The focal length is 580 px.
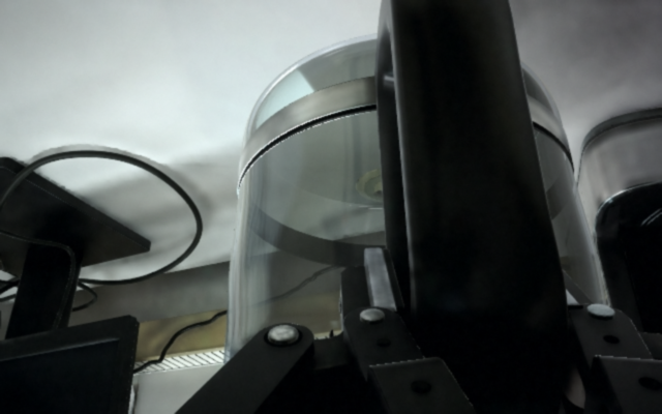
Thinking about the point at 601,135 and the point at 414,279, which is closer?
the point at 414,279

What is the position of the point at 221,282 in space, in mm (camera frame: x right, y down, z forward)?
(-168, 115, 895)

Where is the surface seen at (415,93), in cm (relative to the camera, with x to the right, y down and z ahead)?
(1.9, -2.6, 13.4)

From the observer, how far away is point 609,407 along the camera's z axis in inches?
3.55

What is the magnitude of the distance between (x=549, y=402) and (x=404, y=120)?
0.215ft

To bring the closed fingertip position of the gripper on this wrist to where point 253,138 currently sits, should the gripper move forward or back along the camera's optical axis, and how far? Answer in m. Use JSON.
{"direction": "forward", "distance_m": 0.071}

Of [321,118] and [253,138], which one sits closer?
[321,118]

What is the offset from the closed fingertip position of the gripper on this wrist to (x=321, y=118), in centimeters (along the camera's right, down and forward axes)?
(-3.5, -5.2, 4.3)

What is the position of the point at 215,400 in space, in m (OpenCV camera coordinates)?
(-0.019, 0.032, 0.097)

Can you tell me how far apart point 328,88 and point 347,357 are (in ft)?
0.403

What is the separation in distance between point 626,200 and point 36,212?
25.18 inches

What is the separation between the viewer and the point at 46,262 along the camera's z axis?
766 millimetres

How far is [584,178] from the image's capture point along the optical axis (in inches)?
14.73

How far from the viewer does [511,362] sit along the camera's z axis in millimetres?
108

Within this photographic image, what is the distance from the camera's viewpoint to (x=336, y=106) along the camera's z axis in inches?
8.17

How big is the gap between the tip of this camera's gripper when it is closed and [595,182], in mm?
228

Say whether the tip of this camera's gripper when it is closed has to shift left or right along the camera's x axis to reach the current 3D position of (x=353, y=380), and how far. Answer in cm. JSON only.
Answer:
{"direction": "left", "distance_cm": 2.7}

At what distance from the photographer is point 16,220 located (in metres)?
0.721

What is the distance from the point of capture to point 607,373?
0.093m

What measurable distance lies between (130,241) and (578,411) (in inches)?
28.67

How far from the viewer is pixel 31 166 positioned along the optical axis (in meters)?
0.605

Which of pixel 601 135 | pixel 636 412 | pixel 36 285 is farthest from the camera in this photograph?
pixel 36 285

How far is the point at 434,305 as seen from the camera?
0.363 feet

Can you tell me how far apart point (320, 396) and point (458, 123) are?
0.064 m

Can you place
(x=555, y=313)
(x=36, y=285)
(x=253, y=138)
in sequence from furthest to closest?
(x=36, y=285)
(x=253, y=138)
(x=555, y=313)

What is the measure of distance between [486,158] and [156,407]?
831mm

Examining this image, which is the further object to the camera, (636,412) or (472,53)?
(472,53)
